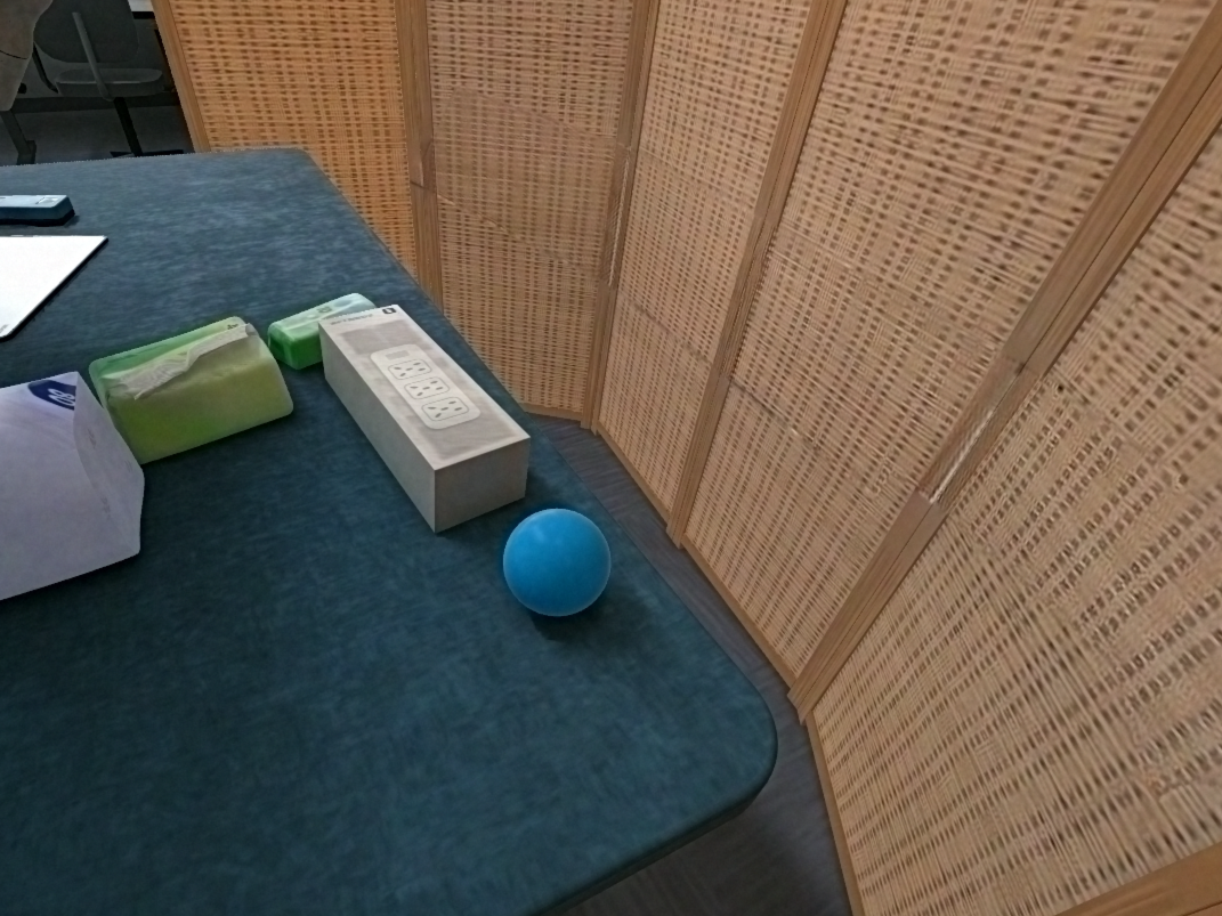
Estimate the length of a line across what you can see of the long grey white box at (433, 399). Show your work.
True size ~ 10.0 cm
Opposite edges: (372, 444), (468, 375)
Size in the image = sqrt((468 - 372)**2 + (444 - 375)**2) = 118 px
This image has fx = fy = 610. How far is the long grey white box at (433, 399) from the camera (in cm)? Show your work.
Depth = focal length * true size / size in the image = 610 * 10.0 / 118 = 51.7 cm
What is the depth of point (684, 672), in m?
0.371
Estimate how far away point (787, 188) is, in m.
0.954
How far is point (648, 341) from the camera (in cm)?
145.3
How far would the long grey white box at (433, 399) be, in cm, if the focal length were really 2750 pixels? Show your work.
Depth = focal length * true size / size in the image = 2750 * 10.0 / 118 = 233.1 cm
